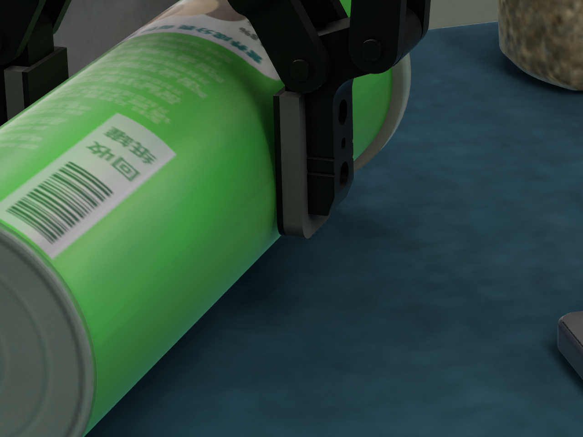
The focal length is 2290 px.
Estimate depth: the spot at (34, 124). About 20.1 in.
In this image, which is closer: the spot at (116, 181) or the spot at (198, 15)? The spot at (116, 181).
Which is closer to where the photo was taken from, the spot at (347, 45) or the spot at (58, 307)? The spot at (58, 307).
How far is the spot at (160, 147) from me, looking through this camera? About 20.3 in.
